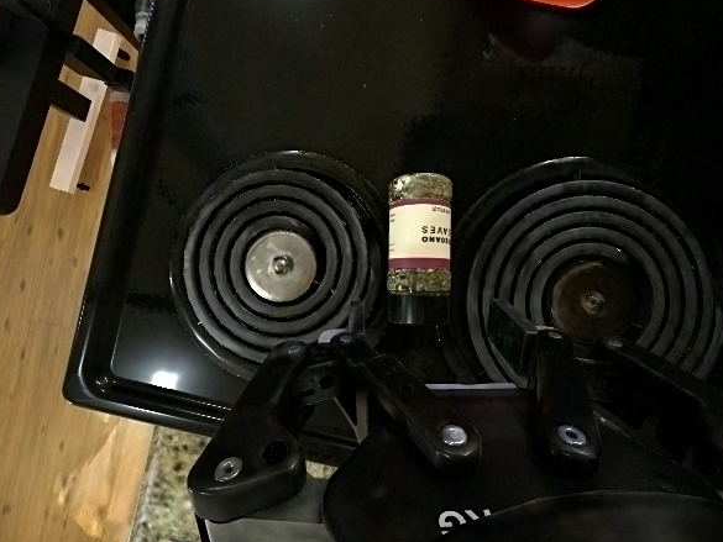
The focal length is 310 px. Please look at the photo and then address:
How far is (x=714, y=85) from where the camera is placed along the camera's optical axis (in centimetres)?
24.7

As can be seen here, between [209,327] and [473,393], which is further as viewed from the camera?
[209,327]

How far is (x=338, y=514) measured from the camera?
0.060 meters

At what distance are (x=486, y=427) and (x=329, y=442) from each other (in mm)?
194

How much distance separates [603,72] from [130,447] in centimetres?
164.4

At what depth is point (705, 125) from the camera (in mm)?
246

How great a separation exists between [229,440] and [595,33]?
36.2 cm

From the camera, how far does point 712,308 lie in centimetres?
22.5

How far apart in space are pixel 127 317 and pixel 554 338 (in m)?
0.296

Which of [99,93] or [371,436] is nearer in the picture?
[371,436]

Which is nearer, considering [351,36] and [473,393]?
[473,393]

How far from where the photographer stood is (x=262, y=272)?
9.31 inches

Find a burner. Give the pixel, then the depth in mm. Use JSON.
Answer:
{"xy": [286, 256], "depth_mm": 236}

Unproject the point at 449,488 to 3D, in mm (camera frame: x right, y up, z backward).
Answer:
(18, -45, -63)

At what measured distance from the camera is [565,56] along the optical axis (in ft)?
0.824

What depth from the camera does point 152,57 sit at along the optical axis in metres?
0.249

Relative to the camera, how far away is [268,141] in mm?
256

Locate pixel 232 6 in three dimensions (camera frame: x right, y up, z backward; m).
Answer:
(-0.104, 0.214, -0.261)

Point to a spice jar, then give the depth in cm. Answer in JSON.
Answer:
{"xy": [430, 240], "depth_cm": 20.5}
